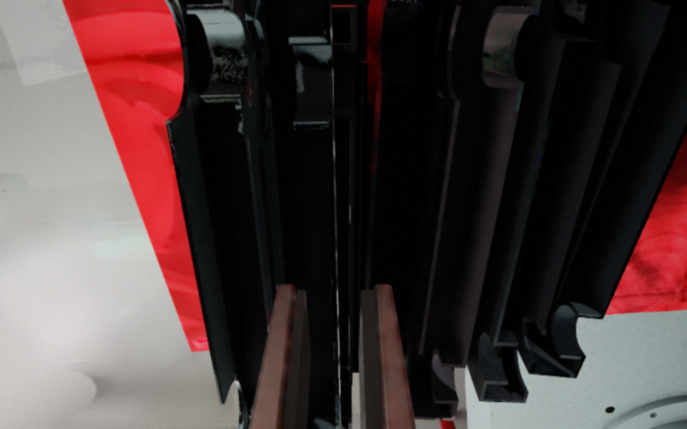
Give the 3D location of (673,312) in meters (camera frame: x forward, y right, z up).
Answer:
(0.534, 0.385, -0.114)

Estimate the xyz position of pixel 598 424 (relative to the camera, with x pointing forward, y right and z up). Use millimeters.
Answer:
(616, 344, -284)

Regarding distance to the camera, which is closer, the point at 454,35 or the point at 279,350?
the point at 279,350

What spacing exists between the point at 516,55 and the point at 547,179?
0.182 ft

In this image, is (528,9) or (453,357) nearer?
(528,9)

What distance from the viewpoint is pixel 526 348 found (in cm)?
21.6

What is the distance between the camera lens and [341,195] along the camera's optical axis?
203 millimetres

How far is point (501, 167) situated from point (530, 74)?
4.0cm

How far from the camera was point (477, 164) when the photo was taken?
19.6cm

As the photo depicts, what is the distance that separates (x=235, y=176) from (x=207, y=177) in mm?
10

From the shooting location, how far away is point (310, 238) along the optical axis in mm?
180

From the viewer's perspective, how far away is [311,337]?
0.20 metres

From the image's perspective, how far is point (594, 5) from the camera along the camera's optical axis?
170 millimetres

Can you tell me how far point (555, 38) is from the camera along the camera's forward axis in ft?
0.52

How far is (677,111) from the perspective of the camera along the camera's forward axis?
0.16 m

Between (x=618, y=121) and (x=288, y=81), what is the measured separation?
118 mm

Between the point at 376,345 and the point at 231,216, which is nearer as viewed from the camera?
the point at 376,345

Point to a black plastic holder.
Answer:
(393, 175)
